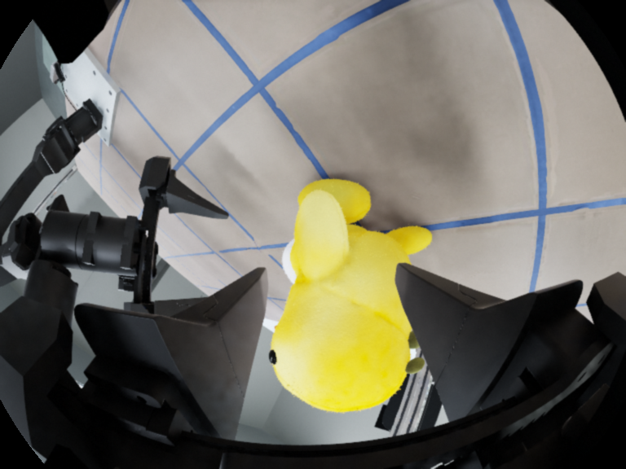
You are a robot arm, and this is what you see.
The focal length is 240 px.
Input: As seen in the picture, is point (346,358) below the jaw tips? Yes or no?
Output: yes
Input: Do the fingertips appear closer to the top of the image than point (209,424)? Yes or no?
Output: yes
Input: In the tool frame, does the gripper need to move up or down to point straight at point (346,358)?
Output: down
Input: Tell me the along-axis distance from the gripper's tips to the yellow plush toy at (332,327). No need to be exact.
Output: approximately 3 centimetres
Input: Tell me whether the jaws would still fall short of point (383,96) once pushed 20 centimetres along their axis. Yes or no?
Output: no
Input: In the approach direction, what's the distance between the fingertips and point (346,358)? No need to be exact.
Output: approximately 1 centimetre
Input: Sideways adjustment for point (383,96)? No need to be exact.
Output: 6 centimetres right
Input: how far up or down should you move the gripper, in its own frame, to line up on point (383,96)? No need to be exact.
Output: 11 centimetres up
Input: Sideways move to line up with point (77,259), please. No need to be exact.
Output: 23 centimetres left
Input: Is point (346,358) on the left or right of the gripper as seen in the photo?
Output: right
